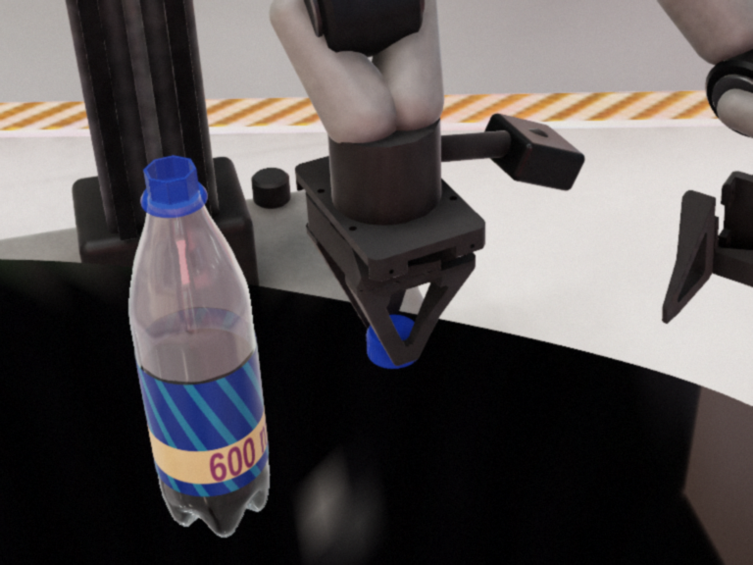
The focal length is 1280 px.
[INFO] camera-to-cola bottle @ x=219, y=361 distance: 0.64 meters.
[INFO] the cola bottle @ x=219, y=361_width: 0.06 meters.
